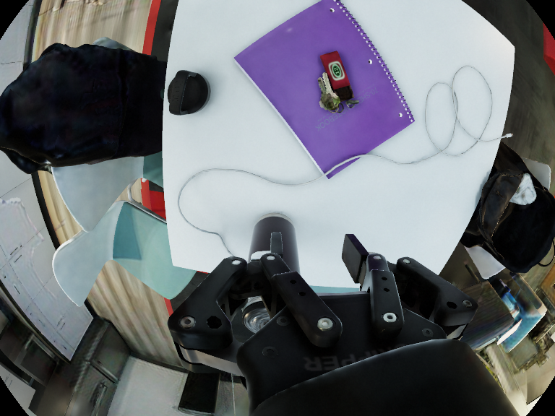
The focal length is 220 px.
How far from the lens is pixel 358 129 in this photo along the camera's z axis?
1.142 feet

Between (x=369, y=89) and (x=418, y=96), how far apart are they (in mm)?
109

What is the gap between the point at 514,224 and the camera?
0.467m

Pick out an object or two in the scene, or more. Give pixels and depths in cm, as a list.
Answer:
- purple notebook (321, 133): 35.3 cm
- black jacket (51, 125): 21.8 cm
- keys (335, 99): 31.6 cm
- thin cable (405, 164): 38.1 cm

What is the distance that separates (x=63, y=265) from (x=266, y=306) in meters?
0.879

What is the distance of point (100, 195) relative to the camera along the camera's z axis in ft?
1.567

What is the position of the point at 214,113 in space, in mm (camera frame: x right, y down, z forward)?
(-107, -162, 348)

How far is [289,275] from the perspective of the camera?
9.5cm

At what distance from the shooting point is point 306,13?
0.257 m

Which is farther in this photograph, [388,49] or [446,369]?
[388,49]

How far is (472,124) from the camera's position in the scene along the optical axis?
334 millimetres

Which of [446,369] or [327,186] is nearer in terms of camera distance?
[446,369]

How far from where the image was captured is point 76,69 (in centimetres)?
21.5

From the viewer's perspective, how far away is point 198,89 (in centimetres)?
30.6

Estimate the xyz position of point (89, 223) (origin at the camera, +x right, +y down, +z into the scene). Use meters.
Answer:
(-0.484, 0.040, 0.431)

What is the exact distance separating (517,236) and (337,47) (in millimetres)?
827

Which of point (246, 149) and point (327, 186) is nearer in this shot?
point (246, 149)

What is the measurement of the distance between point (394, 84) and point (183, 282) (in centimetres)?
103.2
